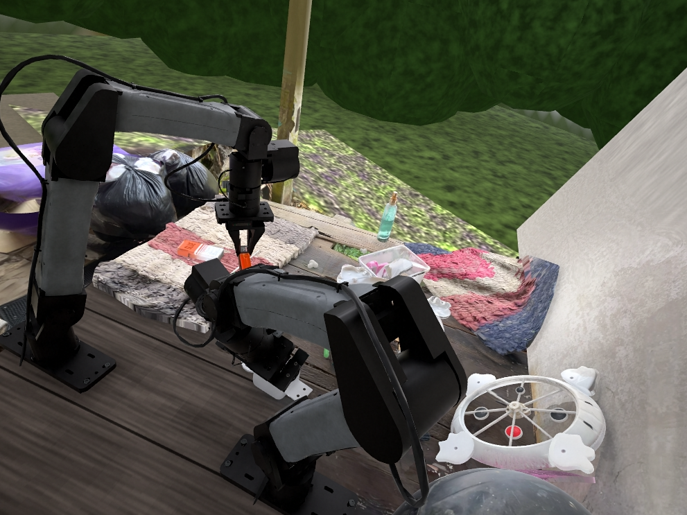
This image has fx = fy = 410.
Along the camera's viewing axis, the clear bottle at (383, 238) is 119.5 cm out.
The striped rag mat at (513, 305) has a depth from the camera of 104.1 cm.
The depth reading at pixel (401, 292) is 34.4 cm.
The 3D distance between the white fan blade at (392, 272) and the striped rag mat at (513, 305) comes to 34.1 cm.
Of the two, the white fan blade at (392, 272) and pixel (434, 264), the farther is pixel (434, 264).
